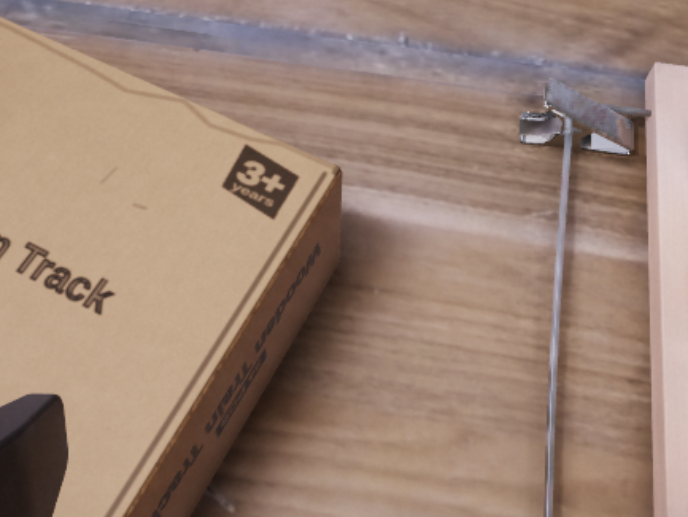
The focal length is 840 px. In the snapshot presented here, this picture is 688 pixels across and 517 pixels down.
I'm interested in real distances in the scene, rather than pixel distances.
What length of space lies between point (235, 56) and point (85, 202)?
14.2 centimetres

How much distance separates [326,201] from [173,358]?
2.82 inches

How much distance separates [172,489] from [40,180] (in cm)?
10.7

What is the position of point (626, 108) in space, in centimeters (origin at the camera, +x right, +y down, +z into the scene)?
(12.0, -6.4, 36.0)

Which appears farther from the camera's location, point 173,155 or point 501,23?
point 501,23

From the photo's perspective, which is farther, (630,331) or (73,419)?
(630,331)

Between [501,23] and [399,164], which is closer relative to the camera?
[399,164]

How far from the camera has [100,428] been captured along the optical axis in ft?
0.761

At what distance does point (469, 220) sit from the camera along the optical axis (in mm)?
345

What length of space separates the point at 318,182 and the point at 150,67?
14.7 centimetres

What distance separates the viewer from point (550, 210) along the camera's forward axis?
34.8 centimetres

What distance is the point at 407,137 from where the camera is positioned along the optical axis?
0.364 m

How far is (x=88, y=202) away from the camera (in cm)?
26.6

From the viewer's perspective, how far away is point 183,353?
243 millimetres

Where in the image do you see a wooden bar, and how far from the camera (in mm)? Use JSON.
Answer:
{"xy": [680, 433], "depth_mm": 289}

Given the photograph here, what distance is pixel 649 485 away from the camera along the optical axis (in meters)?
0.296

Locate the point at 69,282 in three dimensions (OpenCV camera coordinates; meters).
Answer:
(-0.084, 0.007, 0.253)

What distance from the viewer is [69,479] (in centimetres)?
22.5
